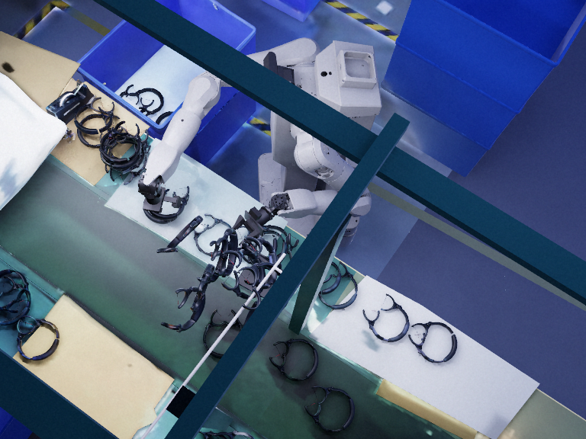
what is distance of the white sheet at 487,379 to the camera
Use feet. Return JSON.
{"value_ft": 7.6}
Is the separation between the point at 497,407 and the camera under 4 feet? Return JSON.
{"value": false}
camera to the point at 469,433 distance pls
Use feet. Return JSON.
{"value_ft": 7.3}
